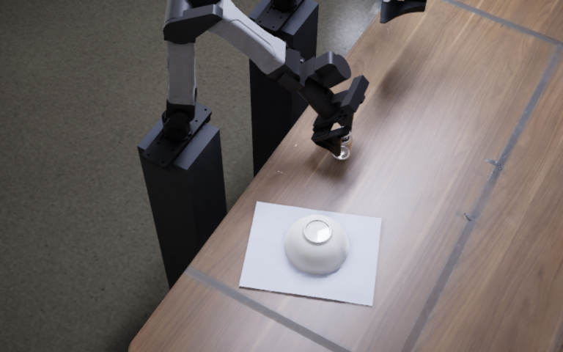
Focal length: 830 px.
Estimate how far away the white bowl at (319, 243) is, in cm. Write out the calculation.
Physical span ~ 13.2 cm
Edge pixels: (294, 267), (338, 223)
Apparent span = sqrt((338 - 294)**2 + (267 - 223)**2) = 62 px
Depth = focal length * physical span / apparent span = 830 * 13.2 / 62 = 176.7 cm
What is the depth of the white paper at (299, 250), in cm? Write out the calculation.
Physical span ~ 27.9 cm
Edge pixels: (247, 244), (376, 261)
Apparent span = sqrt((376 - 247)**2 + (261 - 244)**2) = 130 px
Depth = focal length * physical span / apparent span = 830 * 27.9 / 130 = 178.1 cm
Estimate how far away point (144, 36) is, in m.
3.351
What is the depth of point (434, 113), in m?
1.997
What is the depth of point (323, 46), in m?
3.323
